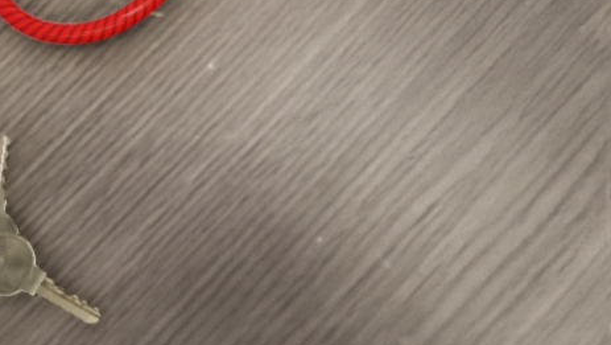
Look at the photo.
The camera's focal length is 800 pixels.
Prompt: Compute the depth of the silver keys near (x=15, y=259) in camera coordinates.
Response: approx. 0.190 m

Prompt: Where along the depth axis is the spot at pixel (x=502, y=183), counting from the camera?
Response: approx. 0.206 m

Prompt: The spot at pixel (x=408, y=17) is less than 0.1 m from camera, true?
Response: nope

